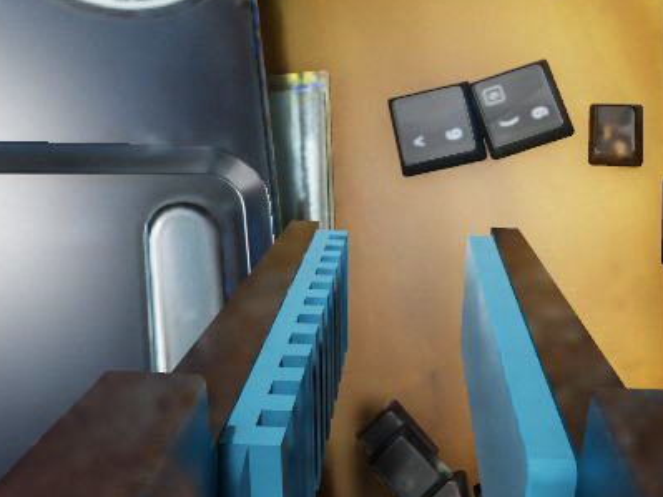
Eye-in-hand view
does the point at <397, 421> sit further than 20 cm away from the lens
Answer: No
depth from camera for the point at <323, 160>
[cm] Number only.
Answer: 14.1
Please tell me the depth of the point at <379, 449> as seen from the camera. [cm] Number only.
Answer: 12.2
